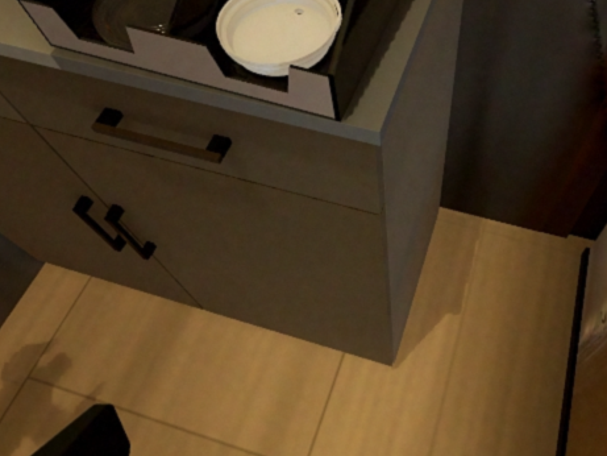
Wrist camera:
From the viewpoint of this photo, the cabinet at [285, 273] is 795mm away.
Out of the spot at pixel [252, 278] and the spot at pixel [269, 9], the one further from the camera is the spot at pixel [252, 278].
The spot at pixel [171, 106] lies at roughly 497mm from the camera.
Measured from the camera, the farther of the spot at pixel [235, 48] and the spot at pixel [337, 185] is the spot at pixel [337, 185].
